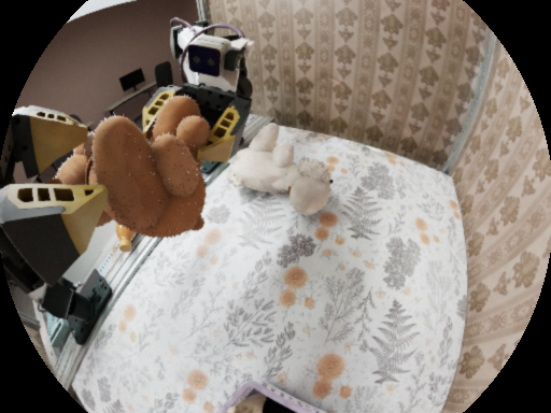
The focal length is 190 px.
Q: Distance of the white plush toy at pixel <243, 172> from the lens? Report lengths in cm. Round it.
A: 41 cm, roughly.
Q: Does the camera see the surface at <444, 319> at a greater distance than the purple plastic laundry basket at pixel <258, 388>? True or false?
A: true
Q: From this vantage point, how far off is the brown plush dog at pixel <166, 208>? Report lengths in cm. Round it.
A: I'd say 15 cm.
Q: Determine the distance from the surface at <294, 222> to the surface at <398, 46>. Report lengths in cm. Round it.
A: I'd say 61 cm.
Q: how far is it the white plush toy at pixel <243, 172> to the brown plush dog at pixel <166, 208>
Report lengths in cm. Round it.
A: Roughly 27 cm in a straight line.
Q: Find the depth of the surface at <453, 300>. Report lengths in cm. Round it.
A: Close to 24 cm.
Q: Please compute the straight-line distance between the surface at <453, 183> and the purple plastic laundry basket at pixel <258, 388>. Report lengths in cm. Round it.
A: It's about 77 cm.
